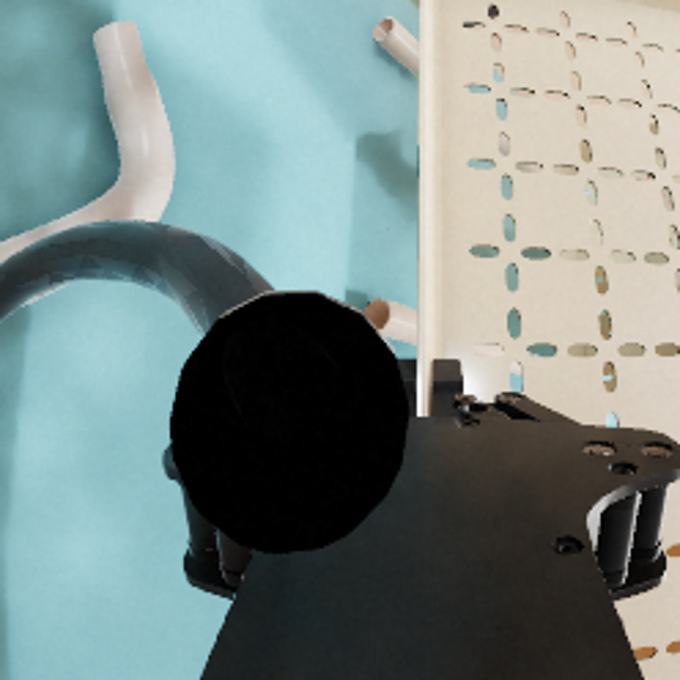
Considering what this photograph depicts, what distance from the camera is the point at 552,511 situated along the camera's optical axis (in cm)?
8.1

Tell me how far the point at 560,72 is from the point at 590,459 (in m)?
0.177

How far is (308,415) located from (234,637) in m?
0.052

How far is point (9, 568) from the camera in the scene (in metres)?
0.166

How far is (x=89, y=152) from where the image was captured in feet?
0.674

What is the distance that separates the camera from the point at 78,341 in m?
0.198

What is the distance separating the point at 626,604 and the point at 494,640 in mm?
139

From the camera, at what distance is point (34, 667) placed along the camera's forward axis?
164mm

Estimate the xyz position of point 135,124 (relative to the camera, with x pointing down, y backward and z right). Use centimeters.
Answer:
(-7.4, -20.3, -7.5)

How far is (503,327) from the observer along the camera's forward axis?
18.9 cm

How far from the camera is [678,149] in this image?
8.00 inches

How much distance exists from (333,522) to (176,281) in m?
0.012

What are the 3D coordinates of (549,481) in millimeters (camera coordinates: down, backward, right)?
(22, -89, 32)

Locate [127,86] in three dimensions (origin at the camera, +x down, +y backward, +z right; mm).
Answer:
(-88, -199, -79)

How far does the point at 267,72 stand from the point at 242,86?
0.022 metres

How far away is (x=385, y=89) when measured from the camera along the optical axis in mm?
369

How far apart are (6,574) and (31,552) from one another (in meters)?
0.011

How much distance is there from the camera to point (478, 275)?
193 mm
